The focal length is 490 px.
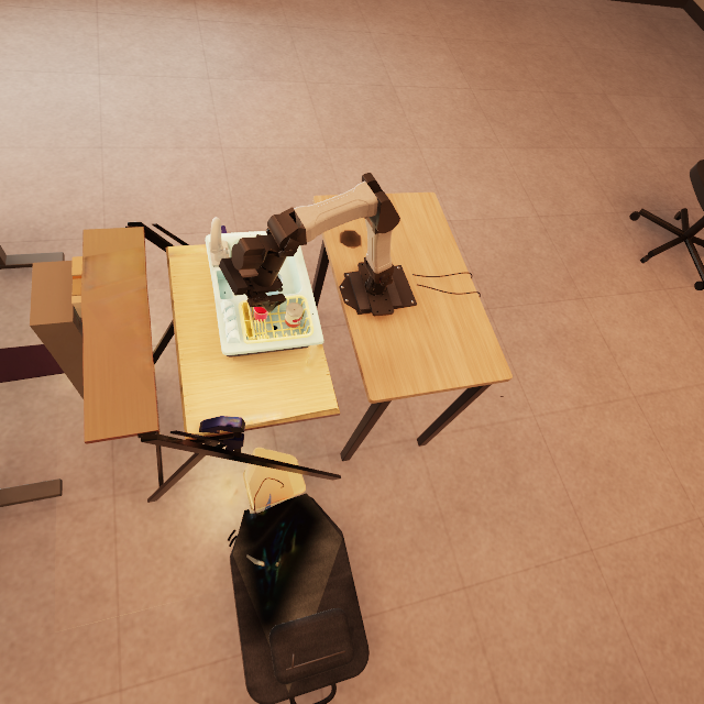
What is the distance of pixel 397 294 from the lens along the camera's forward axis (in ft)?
5.039

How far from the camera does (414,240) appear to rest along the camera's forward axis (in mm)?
1686

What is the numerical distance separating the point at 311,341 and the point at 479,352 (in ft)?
1.811

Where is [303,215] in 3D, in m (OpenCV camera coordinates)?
(-0.106, -0.297, 1.055)

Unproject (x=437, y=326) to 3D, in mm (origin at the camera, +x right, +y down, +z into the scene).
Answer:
(268, -81, 1531)

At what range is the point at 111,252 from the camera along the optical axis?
51.11 inches

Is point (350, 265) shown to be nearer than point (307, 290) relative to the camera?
No

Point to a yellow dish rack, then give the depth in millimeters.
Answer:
(245, 320), 1272 millimeters

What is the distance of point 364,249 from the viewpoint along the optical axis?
5.317 feet

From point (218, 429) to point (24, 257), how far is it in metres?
1.587

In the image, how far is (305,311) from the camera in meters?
1.339

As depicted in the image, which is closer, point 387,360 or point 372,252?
point 372,252

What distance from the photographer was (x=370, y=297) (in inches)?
58.94

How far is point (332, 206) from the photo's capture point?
106.8cm

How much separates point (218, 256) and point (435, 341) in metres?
0.684

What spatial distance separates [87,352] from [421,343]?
2.971 ft

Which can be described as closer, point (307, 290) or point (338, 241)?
point (307, 290)

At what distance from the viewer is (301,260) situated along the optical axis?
4.627 feet
